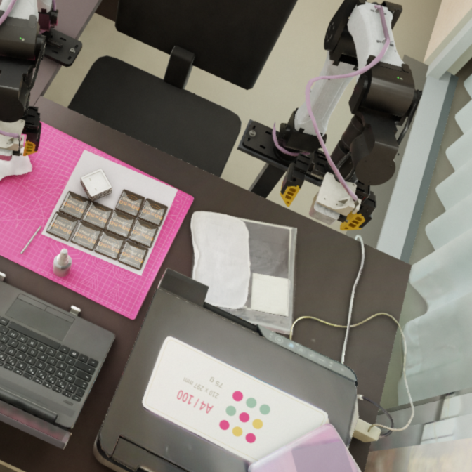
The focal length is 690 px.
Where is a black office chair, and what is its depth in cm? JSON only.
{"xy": [246, 8], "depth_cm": 159.6}
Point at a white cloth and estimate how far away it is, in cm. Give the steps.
Pixel: (220, 264)
Edges: (219, 213), (221, 307)
Size in pixels = sqrt((221 - 219)^2 + (307 - 213)^2) = 94 px
Physical size ≈ 20.3 cm
Depth = focal length * physical size / size in pixels = 690 * 20.3 / 94 = 149.0 cm
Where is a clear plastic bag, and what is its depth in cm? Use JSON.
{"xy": [272, 315], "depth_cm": 140.1}
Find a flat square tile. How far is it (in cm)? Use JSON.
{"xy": [87, 232], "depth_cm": 139.3}
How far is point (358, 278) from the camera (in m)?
1.46
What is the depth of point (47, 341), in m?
1.24
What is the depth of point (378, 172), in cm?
99.1
